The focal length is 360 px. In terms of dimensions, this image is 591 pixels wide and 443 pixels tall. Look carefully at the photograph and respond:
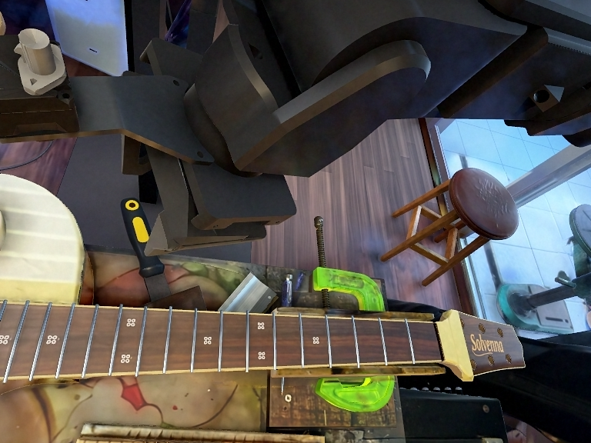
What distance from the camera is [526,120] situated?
0.267 meters

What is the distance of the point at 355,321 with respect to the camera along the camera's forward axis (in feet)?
1.222

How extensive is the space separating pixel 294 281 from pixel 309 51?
404 mm

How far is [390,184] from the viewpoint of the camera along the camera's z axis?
6.350 ft

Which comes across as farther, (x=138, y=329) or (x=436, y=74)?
(x=138, y=329)

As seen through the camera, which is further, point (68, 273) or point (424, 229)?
point (424, 229)

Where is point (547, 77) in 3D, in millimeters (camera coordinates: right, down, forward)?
(141, -81, 200)

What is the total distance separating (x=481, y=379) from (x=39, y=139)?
0.981 meters

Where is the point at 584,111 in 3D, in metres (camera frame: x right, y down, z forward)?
(0.192, -0.073, 0.238)

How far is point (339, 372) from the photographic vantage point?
0.356 m

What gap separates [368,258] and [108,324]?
146.2cm

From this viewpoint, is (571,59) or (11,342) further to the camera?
(11,342)

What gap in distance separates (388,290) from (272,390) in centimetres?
129.2

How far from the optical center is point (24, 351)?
0.264 meters

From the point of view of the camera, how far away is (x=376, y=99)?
137 mm

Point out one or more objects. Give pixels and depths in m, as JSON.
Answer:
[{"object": "brown wooden stool", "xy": [492, 214], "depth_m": 1.315}, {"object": "guitar", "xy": [50, 274], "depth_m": 0.300}]

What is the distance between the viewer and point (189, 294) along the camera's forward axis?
0.410 m

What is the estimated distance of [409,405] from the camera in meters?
0.643
